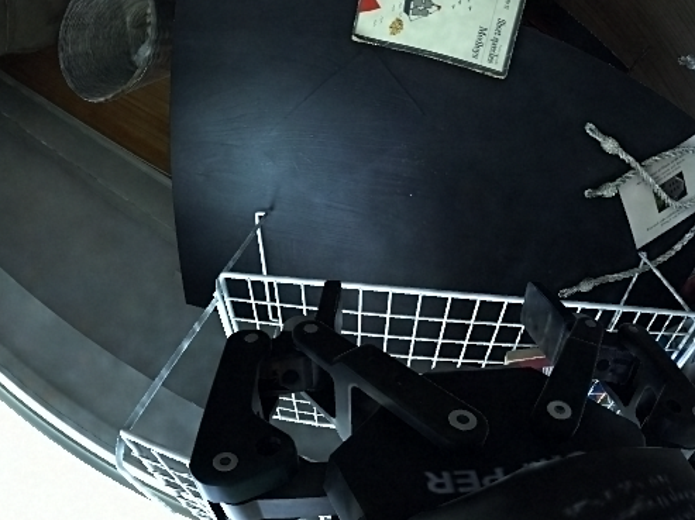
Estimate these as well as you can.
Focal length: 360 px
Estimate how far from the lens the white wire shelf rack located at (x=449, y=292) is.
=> 12.2 inches
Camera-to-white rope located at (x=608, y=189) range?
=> 15.1 inches
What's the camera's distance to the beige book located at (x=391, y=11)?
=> 12.8 inches
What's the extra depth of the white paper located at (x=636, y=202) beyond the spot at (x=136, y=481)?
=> 8.3 inches
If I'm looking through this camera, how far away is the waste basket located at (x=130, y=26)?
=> 25.4 inches
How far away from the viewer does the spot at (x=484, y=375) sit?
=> 3.6 inches
